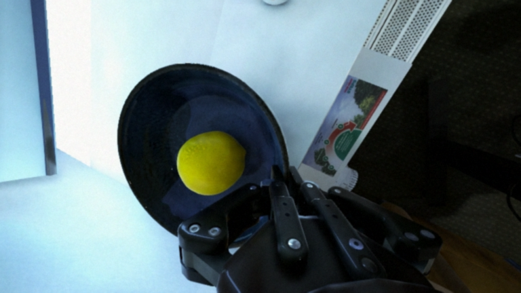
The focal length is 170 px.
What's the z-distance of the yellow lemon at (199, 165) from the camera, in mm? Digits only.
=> 155
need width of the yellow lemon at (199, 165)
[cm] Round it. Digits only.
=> 7
